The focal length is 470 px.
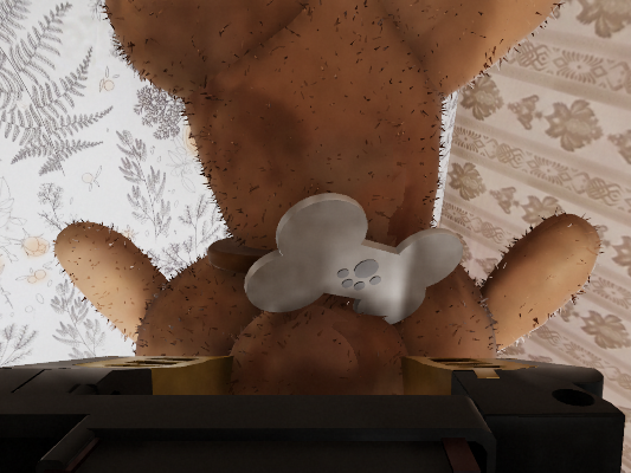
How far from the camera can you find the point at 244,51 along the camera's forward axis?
0.14 metres

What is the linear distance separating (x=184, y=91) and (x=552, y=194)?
61.2cm

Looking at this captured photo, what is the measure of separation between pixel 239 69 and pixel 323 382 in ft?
0.32

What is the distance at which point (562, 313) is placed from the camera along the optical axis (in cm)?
71.9

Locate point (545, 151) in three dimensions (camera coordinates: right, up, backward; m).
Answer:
(0.313, 0.115, -0.624)

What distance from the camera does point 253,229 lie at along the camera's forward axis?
0.15 m

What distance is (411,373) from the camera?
118 mm

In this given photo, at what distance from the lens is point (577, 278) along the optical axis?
159 millimetres

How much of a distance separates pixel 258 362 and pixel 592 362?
0.76 meters

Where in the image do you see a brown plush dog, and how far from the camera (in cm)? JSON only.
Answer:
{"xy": [341, 299], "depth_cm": 14.0}

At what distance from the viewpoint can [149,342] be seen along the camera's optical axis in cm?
17.0

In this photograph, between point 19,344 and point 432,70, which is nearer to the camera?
point 432,70

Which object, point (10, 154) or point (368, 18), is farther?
point (10, 154)

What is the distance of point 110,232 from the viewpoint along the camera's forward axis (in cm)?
21.1

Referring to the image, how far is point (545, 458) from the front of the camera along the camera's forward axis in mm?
65

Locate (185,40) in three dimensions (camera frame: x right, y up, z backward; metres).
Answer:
(-0.037, 0.056, -0.137)

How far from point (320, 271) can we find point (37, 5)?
0.30m

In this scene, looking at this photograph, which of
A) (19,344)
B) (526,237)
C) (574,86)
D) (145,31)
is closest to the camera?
(145,31)
